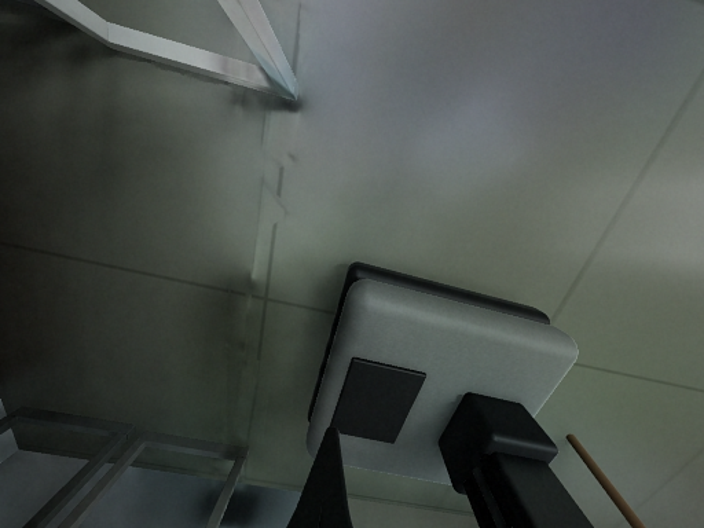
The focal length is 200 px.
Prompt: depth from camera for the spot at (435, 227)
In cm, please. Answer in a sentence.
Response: That's 50.3 cm.

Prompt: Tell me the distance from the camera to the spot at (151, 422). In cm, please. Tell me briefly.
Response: About 70.9 cm.

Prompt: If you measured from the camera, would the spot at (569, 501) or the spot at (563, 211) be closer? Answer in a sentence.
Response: That would be the spot at (569, 501).

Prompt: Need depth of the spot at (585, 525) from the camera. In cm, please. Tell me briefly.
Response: 27.2 cm from the camera.

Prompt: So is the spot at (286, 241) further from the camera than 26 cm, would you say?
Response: yep

